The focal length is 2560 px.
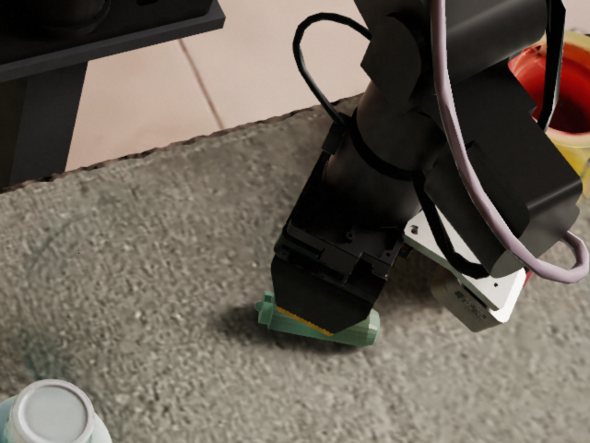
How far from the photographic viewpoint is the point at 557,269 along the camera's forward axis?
126.8 cm

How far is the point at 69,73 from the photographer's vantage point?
1.69 metres

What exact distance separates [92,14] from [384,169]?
1.134ft

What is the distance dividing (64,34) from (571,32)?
0.33m

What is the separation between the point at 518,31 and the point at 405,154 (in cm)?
10.3

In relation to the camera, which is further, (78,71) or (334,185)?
(78,71)

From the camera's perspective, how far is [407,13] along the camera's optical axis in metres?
1.25

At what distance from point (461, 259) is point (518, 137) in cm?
7.5

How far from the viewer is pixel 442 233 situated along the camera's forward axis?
1326mm

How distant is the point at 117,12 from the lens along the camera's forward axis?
1.65 m

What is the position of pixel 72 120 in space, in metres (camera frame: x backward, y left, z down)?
(-1.740, 0.151, -0.069)

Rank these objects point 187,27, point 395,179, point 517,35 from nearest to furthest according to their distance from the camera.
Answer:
point 517,35 < point 395,179 < point 187,27

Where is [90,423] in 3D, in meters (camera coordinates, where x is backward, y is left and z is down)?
(-1.302, 0.104, 0.102)

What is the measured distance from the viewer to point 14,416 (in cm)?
129.6

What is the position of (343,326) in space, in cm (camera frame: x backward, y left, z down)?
(-141.4, -2.7, 5.8)

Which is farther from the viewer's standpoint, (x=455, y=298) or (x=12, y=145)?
(x=12, y=145)

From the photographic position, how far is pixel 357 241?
4.526 ft

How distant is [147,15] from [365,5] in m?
0.40

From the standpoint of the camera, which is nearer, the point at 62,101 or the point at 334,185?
the point at 334,185

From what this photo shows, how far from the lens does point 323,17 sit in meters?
1.33

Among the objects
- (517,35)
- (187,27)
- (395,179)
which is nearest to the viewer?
(517,35)

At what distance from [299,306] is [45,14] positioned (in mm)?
308

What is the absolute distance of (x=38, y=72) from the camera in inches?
64.37
